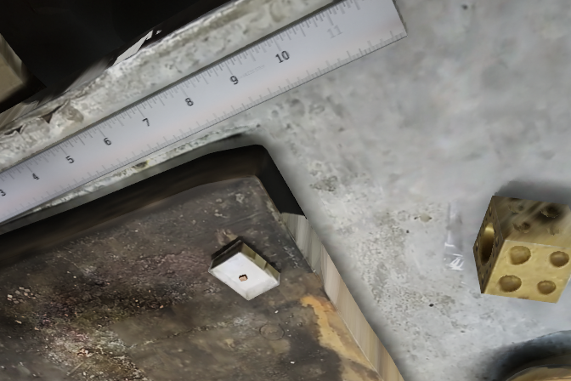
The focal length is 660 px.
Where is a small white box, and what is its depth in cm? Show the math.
Position in the image: (220, 267)
Endpoints: (221, 253), (266, 290)
Size in pixels = sqrt((266 - 221)^2 + (290 - 253)^2) = 58 px
Physical size ≈ 3.1 cm
Depth = focal length * physical size / size in pixels = 660 * 3.1 / 58 = 35.3 cm
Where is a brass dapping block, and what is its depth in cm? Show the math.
Position in the image: (532, 251)
Endpoints: (522, 299), (534, 200)
Size in pixels = sqrt((534 - 522)^2 + (299 - 200)^2) = 100 px
Physical size ≈ 4.9 cm
Depth = focal length * physical size / size in pixels = 660 * 4.9 / 100 = 32.3 cm
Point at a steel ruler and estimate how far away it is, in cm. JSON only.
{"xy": [232, 76], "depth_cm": 30.4}
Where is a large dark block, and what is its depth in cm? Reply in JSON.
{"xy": [157, 363], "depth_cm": 40.8}
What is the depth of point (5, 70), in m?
0.349
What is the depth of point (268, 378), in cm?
40.3
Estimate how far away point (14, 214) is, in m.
0.377
